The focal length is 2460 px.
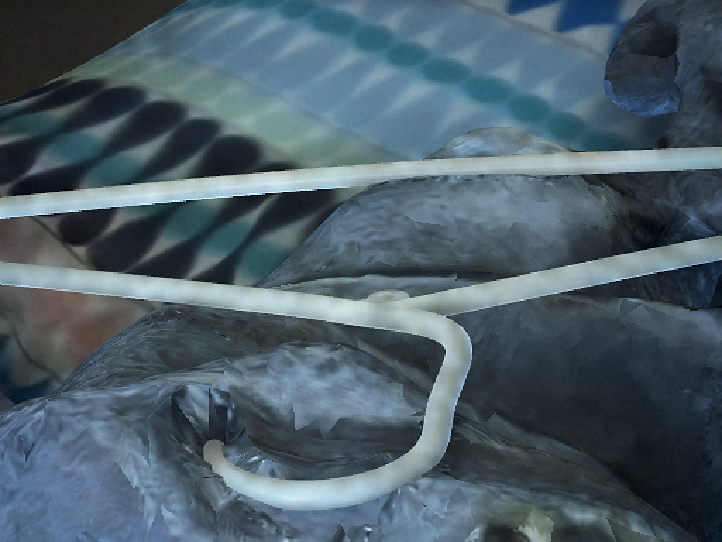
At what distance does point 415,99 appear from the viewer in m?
0.92

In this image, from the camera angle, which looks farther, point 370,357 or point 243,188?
point 243,188

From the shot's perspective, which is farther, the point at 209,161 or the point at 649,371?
the point at 209,161

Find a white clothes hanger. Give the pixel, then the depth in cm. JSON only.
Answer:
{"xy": [327, 494], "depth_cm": 56.4}

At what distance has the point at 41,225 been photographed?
84.0 cm

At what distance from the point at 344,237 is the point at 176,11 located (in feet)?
0.88

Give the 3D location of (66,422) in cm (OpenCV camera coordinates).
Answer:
(-6.9, 3.6, 57.7)

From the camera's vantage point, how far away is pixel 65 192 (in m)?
0.80

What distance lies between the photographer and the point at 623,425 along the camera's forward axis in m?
0.72

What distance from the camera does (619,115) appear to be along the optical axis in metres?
0.91

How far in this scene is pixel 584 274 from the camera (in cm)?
67.4

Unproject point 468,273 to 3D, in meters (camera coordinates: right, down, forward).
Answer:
(0.032, 0.001, 0.729)

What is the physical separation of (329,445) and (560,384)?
147mm

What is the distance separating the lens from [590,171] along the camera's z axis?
772 millimetres

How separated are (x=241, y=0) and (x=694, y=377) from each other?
0.34 m

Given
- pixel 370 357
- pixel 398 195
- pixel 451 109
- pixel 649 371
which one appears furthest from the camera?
pixel 451 109

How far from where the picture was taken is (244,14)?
964 mm

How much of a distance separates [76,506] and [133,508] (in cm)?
1.3
